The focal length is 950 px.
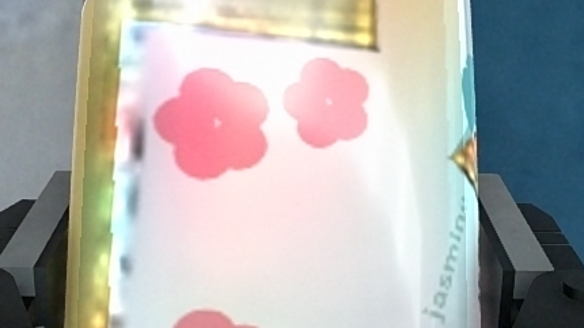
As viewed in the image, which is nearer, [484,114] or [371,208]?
[371,208]

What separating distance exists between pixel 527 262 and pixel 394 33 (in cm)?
3.5

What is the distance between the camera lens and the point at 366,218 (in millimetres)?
122

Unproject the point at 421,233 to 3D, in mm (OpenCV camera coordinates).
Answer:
(17, 9, 123)

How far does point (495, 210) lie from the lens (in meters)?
0.138

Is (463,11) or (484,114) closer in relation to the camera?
(463,11)

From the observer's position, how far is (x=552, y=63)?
27.2cm

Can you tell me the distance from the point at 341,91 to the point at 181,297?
34mm

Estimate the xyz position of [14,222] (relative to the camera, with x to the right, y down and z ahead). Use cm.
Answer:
(-4.1, 0.9, 14.1)

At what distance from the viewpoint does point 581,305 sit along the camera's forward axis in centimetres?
11.0

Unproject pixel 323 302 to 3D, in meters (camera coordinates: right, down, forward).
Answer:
(0.004, 0.018, 0.121)

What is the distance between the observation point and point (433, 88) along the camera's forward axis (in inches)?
4.98

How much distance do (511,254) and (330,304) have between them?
25 mm

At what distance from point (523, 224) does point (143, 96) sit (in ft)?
0.183

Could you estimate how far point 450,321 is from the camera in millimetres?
122

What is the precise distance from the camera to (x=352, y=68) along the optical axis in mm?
125

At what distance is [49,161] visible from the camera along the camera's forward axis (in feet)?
0.710

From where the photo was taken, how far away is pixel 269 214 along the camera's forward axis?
0.401 ft

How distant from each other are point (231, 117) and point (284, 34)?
1.3 cm

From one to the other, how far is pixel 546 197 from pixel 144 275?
17.0cm
